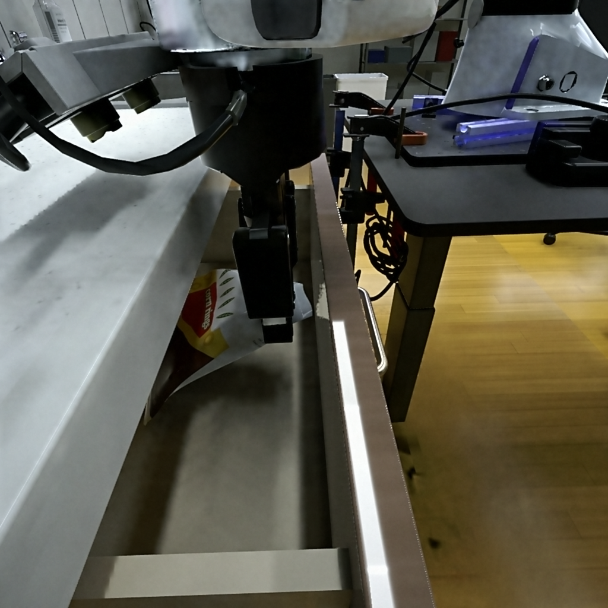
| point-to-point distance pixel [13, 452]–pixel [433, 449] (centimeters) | 107.1 |
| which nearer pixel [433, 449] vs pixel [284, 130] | pixel [284, 130] |
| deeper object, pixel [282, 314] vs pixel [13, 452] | pixel [282, 314] |
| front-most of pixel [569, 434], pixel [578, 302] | pixel [569, 434] |
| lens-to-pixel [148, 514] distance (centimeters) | 22.7 |
